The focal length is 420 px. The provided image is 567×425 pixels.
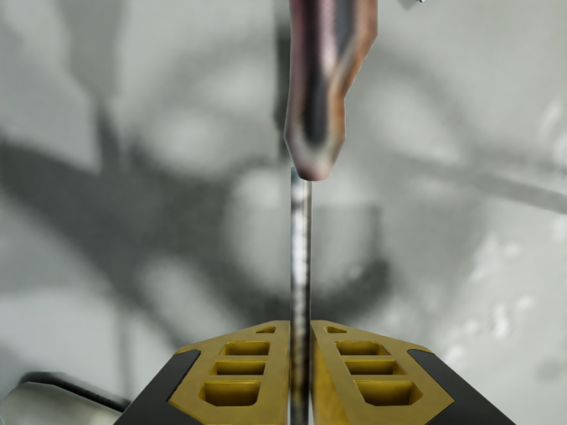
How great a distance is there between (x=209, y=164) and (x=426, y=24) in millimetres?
104

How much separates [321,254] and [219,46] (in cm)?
9.7

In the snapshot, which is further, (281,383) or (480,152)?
(480,152)

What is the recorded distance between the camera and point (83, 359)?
0.189m

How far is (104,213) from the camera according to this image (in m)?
0.174

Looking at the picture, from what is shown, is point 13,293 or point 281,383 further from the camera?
point 13,293

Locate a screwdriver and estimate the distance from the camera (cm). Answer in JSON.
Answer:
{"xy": [315, 144], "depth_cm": 9.2}

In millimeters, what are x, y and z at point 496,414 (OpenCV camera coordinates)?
(34, 32, 66)

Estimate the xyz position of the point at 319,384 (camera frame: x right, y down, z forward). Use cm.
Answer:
(0.8, 4.1, 9.9)

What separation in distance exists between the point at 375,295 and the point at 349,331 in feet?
0.287

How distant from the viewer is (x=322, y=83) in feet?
0.295

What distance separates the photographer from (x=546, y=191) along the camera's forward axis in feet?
0.617

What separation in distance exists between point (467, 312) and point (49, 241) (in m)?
0.192

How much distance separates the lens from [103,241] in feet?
0.581

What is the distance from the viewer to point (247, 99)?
168 millimetres

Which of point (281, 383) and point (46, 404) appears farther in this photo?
point (46, 404)

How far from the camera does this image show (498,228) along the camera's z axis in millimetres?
190

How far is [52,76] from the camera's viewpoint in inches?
6.31
